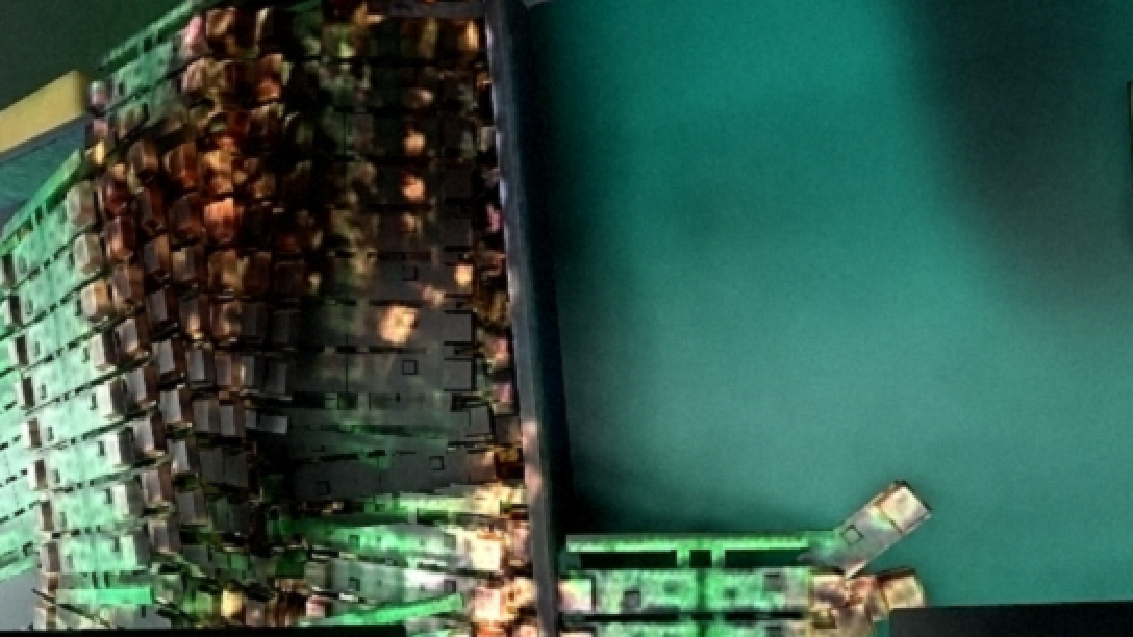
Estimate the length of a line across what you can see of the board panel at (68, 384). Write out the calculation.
True size ~ 11.0 cm
Endpoints: (38, 189), (102, 603)
Size in pixels = sqrt((102 - 38)**2 + (603 - 189)**2) = 419 px
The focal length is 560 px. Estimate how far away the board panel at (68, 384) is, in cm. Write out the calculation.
Depth = focal length * true size / size in pixels = 560 * 11.0 / 419 = 14.7 cm
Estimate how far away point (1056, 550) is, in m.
0.12
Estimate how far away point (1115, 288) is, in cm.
11.4
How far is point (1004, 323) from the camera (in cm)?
12.0
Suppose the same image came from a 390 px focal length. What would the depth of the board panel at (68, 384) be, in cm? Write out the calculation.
Depth = focal length * true size / size in pixels = 390 * 11.0 / 419 = 10.2 cm
